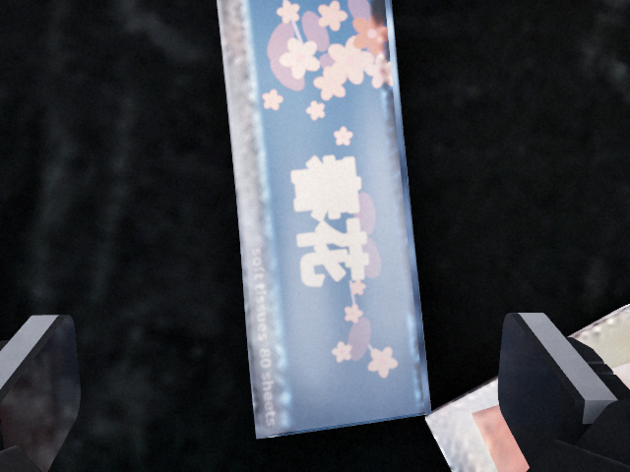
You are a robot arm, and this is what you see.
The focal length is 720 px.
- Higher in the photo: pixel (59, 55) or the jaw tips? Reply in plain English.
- Pixel (59, 55) is higher in the photo.
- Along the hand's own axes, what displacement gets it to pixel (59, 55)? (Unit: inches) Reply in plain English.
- The TCP reaches pixel (59, 55) after a tool-frame translation of 3.0 inches left, 2.1 inches up and 4.3 inches forward.
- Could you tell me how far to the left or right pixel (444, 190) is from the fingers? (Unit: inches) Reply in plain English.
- To be in line with pixel (444, 190), the fingertips should slide 2.0 inches right.
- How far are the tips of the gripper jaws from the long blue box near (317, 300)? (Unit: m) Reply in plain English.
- The Euclidean distance from the gripper fingertips to the long blue box near (317, 300) is 0.050 meters.
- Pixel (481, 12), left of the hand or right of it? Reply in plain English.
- With respect to the fingers, pixel (481, 12) is located on the right.
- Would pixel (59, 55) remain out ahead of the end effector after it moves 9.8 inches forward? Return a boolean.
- false
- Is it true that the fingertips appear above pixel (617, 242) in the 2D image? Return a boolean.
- False.
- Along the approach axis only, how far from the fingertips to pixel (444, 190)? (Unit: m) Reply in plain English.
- The along-axis distance from the fingertips to pixel (444, 190) works out to 0.093 meters.
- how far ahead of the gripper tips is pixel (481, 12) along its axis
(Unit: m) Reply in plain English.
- Projected onto the approach axis, the distance from the fingertips to pixel (481, 12) comes to 0.113 meters.
